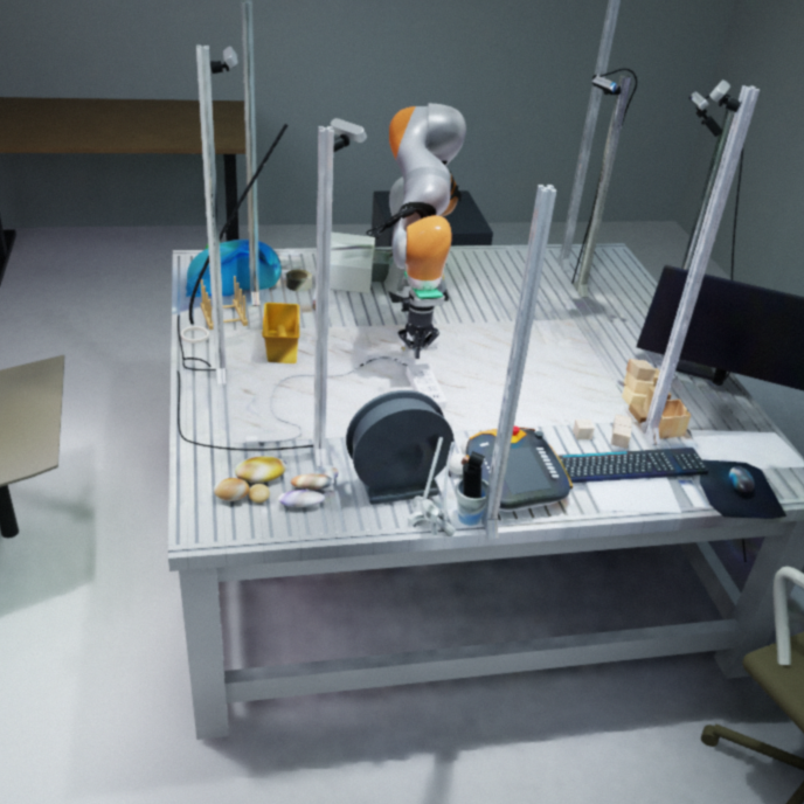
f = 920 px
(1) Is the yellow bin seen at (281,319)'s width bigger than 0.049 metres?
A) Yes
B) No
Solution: A)
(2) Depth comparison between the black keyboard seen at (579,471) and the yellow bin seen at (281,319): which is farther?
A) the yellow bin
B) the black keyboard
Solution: A)
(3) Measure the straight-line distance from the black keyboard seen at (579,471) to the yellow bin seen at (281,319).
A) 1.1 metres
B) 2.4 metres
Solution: A)
